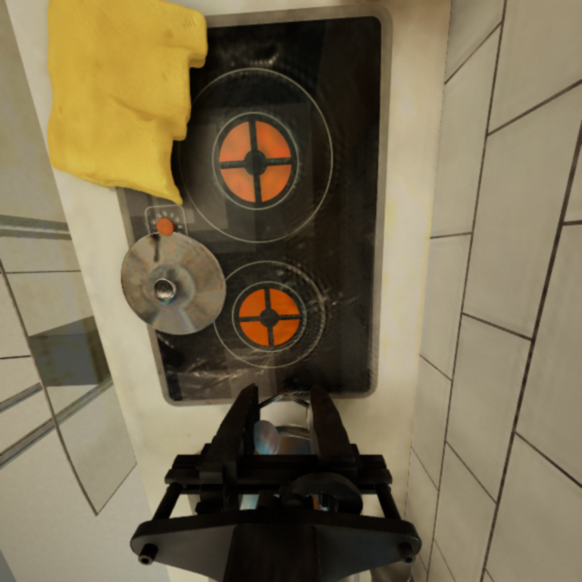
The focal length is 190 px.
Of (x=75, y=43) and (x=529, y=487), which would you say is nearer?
(x=529, y=487)

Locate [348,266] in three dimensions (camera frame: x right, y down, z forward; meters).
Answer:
(0.045, -0.019, 0.148)

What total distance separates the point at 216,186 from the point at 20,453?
660 millimetres

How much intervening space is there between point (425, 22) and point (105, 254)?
272 mm

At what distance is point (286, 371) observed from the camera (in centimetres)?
16.7

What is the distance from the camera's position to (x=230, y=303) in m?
0.155

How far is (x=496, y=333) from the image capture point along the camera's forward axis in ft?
0.335

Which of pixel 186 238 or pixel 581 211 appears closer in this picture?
pixel 581 211

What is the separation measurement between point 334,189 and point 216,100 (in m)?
0.097

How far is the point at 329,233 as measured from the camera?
0.468 ft

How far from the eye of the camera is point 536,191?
0.270 ft

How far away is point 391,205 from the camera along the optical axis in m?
0.142

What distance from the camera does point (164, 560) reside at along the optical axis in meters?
0.069

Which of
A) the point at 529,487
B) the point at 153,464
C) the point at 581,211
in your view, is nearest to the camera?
the point at 581,211

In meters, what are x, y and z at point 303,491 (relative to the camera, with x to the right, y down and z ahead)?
(0.005, 0.076, 0.072)

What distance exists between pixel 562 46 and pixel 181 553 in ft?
0.768

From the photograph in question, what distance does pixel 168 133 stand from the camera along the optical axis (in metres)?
0.111
